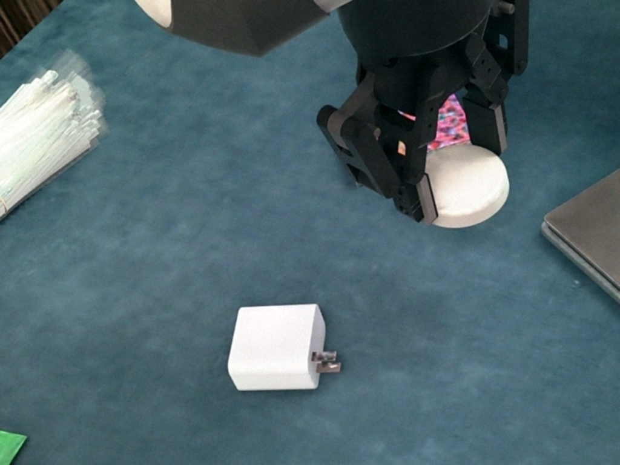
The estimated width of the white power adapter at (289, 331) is 5.9cm.
